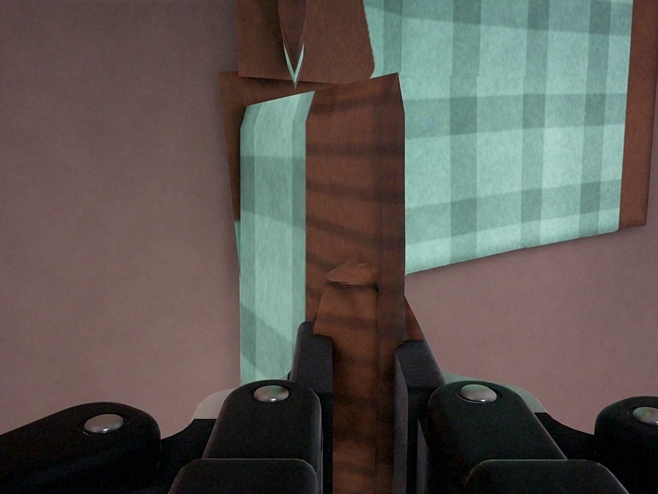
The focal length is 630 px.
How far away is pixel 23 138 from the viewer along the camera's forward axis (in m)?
0.173

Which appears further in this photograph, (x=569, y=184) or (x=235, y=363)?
(x=569, y=184)

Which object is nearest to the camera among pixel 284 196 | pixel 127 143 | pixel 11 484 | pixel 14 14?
pixel 11 484

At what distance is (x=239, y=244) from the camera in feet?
0.562

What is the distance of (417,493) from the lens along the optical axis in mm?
85

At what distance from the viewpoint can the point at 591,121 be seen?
28.7cm

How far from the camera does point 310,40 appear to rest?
18.1 cm

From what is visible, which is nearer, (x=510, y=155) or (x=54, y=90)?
(x=54, y=90)

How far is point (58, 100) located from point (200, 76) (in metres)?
0.042

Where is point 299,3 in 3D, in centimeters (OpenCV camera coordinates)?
(-0.4, -3.5, 9.1)

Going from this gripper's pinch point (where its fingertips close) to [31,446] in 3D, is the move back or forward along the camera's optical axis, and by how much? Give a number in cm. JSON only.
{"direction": "back", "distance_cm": 5.7}

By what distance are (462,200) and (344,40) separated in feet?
0.289

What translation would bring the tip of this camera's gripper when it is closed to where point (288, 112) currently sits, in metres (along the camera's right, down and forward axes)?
(-0.014, -0.052, 0.014)

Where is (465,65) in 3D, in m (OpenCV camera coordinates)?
(0.053, -0.070, 0.244)

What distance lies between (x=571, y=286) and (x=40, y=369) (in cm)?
23.6

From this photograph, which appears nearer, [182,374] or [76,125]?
[76,125]

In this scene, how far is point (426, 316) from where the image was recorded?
260 mm

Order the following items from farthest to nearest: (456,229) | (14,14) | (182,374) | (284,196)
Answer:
(456,229) → (182,374) → (14,14) → (284,196)

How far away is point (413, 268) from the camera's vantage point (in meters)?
0.246

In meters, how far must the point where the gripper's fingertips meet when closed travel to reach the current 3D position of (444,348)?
0.154

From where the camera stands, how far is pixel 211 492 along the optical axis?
1.91 inches

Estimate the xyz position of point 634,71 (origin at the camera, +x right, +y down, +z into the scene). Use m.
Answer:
(0.143, -0.082, 0.297)

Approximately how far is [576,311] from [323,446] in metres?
0.257

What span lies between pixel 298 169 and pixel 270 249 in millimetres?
26

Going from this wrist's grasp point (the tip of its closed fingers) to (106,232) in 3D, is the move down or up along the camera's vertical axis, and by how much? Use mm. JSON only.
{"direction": "up", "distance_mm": 27}

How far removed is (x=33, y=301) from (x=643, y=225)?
284 mm

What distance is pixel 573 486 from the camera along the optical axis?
0.049 metres
